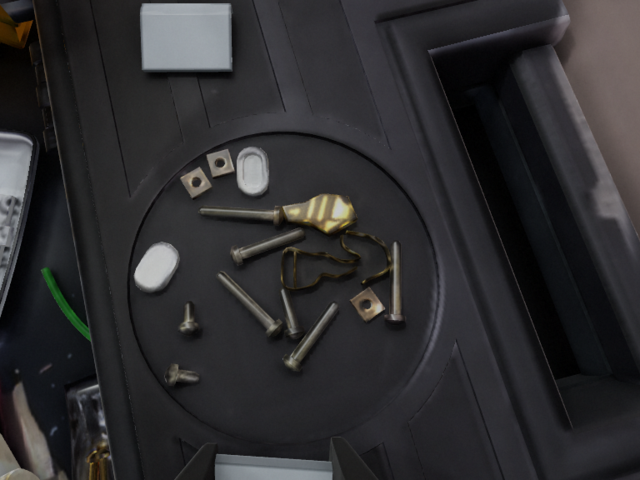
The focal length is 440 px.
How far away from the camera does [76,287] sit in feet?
0.577

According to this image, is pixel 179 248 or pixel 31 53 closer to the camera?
pixel 179 248

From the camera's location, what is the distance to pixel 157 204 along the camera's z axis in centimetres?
12.7

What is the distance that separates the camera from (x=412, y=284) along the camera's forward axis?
0.130 meters

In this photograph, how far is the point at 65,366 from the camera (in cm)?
16.9

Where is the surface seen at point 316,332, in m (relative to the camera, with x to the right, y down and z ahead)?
(-0.001, 0.025, 0.121)

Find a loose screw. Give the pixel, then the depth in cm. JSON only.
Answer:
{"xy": [396, 286], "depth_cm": 12.6}

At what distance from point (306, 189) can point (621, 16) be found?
4.46 inches

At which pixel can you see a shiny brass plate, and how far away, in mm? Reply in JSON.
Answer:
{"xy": [329, 217], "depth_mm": 128}

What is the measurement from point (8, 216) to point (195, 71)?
0.107 m

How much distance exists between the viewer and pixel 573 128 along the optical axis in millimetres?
157

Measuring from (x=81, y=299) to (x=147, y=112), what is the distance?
90mm

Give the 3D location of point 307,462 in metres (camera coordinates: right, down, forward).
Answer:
(-0.003, 0.050, 0.098)

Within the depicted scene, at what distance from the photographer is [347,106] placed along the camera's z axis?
139 mm

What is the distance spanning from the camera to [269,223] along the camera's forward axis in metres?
0.129

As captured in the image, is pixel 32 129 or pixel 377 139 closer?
pixel 377 139

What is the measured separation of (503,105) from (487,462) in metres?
0.125

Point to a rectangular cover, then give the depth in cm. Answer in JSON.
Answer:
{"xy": [165, 47], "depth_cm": 13.2}

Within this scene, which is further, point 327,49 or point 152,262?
point 327,49

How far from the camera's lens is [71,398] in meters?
0.162
